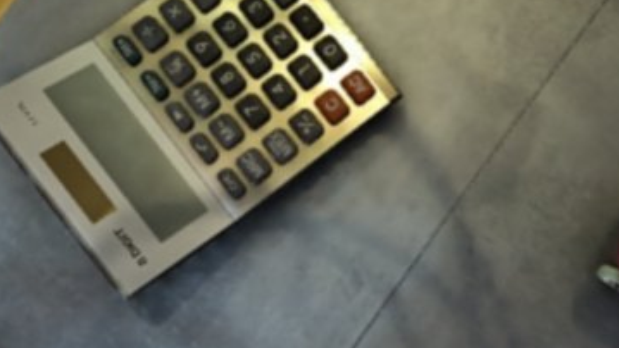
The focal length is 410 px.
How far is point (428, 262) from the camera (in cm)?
18.8
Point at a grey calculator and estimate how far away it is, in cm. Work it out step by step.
Position in the image: (226, 140)
Edges: (124, 15), (265, 202)
Span in the image = √((265 − 124)² + (202 − 15)²) = 234 px
Physical span ≈ 10.0 cm
Depth = focal length × physical span ÷ span in the image = 410 × 10.0 ÷ 234 = 17.5 cm
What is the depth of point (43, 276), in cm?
18.9
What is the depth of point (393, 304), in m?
0.188
